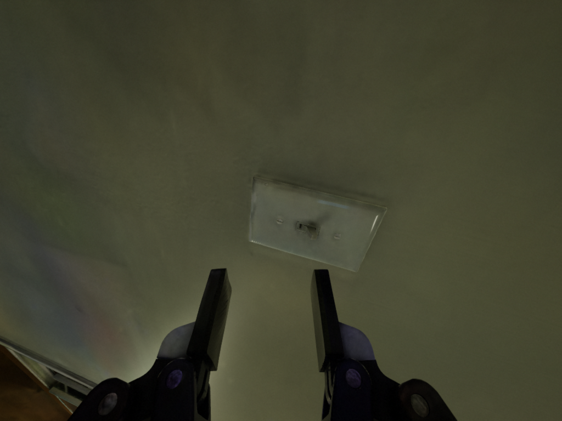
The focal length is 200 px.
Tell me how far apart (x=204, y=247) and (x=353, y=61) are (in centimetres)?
25.1

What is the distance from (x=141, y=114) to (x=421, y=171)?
262 millimetres

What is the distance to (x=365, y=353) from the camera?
76 mm

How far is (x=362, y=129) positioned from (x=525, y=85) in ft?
0.308

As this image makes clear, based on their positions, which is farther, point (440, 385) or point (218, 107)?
point (440, 385)

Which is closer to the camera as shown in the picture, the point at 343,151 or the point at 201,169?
the point at 343,151

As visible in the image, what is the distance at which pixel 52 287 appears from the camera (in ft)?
1.537

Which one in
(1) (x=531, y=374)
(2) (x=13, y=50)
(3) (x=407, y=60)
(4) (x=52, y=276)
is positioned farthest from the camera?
(4) (x=52, y=276)

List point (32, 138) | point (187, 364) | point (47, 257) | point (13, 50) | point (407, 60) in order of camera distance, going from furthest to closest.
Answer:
point (47, 257)
point (32, 138)
point (13, 50)
point (407, 60)
point (187, 364)

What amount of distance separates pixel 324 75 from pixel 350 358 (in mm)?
169

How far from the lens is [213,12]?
149mm

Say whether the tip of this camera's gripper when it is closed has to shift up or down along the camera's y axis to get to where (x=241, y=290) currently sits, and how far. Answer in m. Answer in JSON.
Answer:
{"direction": "down", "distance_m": 0.078}

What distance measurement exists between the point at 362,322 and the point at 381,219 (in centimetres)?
15.4

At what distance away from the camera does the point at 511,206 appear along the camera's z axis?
0.157m

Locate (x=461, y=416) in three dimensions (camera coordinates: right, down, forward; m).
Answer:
(0.262, 0.299, 0.296)

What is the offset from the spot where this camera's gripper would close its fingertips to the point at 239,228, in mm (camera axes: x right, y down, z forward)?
(-43, -16, 128)

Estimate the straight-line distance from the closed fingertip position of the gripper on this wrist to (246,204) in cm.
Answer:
12.2

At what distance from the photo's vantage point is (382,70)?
139mm

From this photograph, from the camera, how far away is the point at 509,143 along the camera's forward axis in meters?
0.140

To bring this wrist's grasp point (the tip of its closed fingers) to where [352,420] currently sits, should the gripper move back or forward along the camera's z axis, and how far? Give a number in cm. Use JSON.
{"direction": "back", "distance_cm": 5.3}

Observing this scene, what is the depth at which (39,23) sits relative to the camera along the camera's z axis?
0.187 meters

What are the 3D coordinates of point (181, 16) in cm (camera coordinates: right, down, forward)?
(-7.5, -14.8, 15.5)

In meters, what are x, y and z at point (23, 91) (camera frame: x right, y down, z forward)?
(-0.287, -0.133, 0.227)

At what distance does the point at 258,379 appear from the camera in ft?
1.358

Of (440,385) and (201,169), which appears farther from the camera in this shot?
(440,385)

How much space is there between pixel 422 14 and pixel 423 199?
0.124 metres

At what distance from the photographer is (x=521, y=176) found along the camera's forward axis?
147 millimetres
